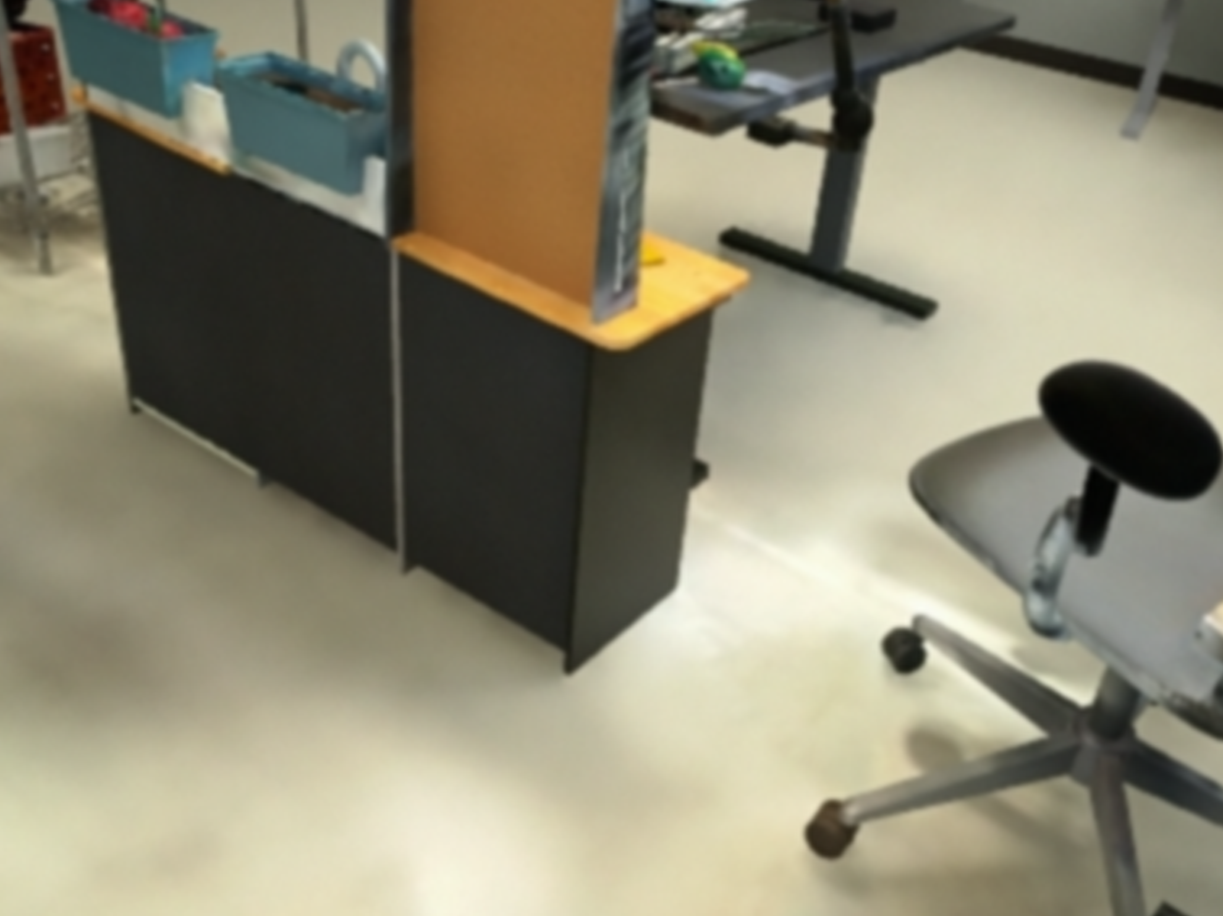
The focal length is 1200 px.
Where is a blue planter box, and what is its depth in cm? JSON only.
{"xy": [331, 111], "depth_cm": 150.5}
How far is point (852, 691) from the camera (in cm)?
181.4
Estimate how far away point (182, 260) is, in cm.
189.3
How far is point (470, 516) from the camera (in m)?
1.741
